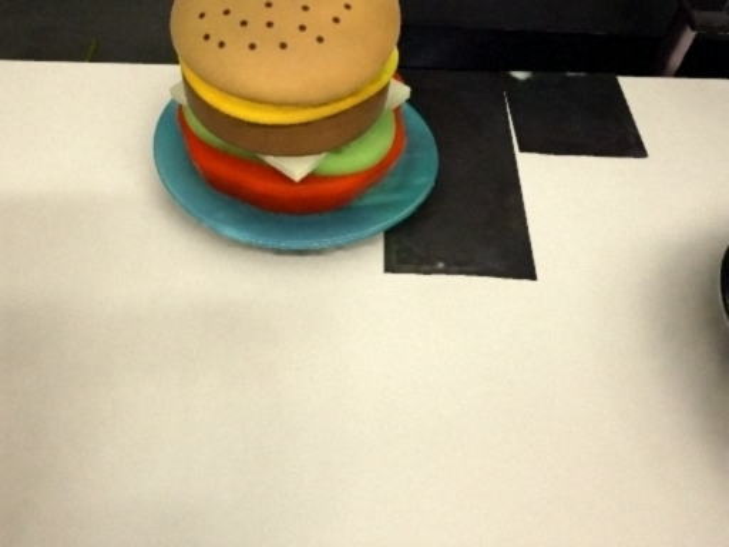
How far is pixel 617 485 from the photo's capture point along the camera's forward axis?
15.6cm

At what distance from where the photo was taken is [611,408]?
0.552 feet

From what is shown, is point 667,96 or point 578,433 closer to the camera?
point 578,433

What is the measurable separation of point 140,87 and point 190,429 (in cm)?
14.8

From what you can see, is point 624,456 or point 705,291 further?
point 705,291

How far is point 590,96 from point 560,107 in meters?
0.016

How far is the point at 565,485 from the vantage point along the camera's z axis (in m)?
0.155

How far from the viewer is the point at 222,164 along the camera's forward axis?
0.617ft

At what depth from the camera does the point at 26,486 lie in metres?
0.150

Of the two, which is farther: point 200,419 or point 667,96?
point 667,96

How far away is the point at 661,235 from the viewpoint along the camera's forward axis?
20.6 cm

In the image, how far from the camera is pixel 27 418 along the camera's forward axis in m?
0.160

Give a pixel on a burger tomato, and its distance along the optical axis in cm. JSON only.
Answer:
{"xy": [208, 160], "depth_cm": 18.9}

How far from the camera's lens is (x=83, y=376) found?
0.550 feet

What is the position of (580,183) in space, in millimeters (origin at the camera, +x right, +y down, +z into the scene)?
(79, -33, 220)

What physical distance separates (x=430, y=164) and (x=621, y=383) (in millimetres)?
96

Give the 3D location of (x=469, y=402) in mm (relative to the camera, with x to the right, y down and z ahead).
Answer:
(29, 36, 168)

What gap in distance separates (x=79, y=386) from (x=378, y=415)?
0.083 m
